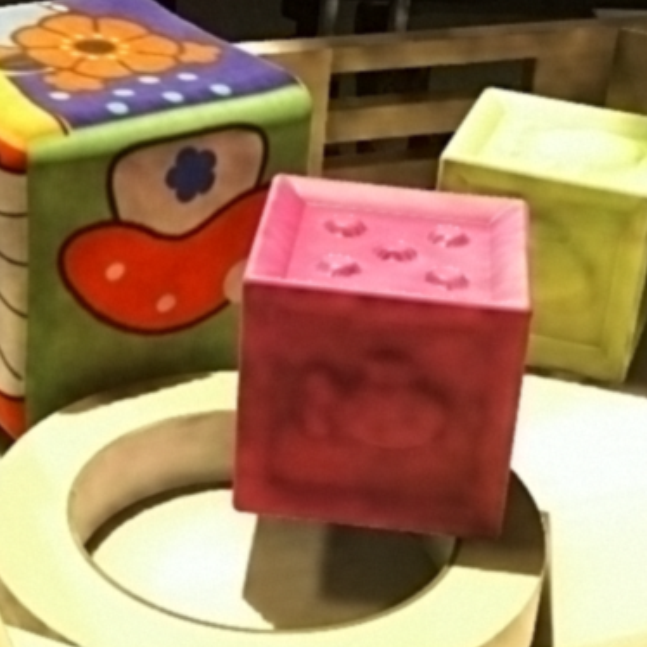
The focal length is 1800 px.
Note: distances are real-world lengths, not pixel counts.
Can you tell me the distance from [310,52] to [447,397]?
190mm

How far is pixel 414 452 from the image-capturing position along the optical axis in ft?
1.150

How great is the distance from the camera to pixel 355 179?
54.1cm

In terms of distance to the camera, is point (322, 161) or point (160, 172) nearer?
point (160, 172)

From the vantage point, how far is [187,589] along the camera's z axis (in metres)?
0.364

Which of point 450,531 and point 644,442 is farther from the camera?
point 644,442

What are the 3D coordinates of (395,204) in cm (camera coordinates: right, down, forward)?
(1.5, -2.4, 37.4)

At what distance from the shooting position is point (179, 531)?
38.2 cm

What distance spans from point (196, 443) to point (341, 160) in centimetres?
16.9

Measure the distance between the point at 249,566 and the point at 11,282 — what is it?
79 mm

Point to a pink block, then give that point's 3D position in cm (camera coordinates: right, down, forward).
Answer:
[431, 327], at (2.0, 0.1, 33.8)

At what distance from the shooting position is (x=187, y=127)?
38.7 cm

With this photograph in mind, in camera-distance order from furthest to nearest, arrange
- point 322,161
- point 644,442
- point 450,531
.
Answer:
point 322,161, point 644,442, point 450,531

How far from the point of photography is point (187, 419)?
1.278 ft

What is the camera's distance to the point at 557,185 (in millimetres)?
434

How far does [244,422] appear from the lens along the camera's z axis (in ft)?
1.138

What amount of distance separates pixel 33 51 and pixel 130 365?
75mm

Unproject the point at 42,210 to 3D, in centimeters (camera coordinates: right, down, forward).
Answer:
(-5.8, -2.3, 37.3)
